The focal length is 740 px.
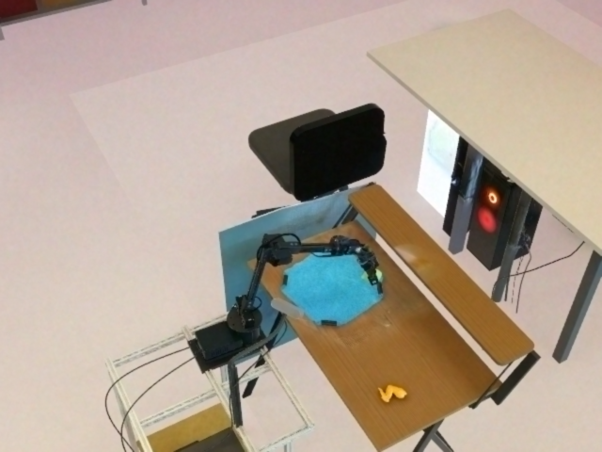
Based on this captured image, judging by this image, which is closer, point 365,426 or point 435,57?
point 365,426

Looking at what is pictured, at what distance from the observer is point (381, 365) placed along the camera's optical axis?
2.159 m

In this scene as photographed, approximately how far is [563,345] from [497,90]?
110.2cm

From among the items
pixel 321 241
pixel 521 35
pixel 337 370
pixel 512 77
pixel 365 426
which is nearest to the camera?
pixel 365 426

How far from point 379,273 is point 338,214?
0.476 m

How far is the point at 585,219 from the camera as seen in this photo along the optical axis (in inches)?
102.59

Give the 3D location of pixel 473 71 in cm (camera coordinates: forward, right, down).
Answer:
(330.4, 77.1, -69.1)

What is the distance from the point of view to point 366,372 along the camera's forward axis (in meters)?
2.142

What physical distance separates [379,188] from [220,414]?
99.0cm

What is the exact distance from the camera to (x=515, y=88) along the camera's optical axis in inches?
126.03

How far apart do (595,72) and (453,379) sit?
6.039ft

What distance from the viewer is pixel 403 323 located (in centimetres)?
227.2

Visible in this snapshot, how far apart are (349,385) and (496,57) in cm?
192.1

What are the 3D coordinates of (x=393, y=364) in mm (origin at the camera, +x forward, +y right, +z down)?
(2161, 271, 405)

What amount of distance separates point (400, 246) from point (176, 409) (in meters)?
0.842

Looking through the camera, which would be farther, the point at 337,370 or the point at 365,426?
the point at 337,370

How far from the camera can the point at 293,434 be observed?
2076 millimetres

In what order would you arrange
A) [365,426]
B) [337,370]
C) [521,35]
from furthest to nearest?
1. [521,35]
2. [337,370]
3. [365,426]

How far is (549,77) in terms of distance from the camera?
3265 millimetres

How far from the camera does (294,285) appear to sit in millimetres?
2381

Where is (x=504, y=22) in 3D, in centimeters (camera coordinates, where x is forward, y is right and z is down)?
(362.4, 99.7, -99.7)

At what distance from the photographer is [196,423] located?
264.2 centimetres

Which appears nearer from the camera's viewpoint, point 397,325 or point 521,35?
point 397,325
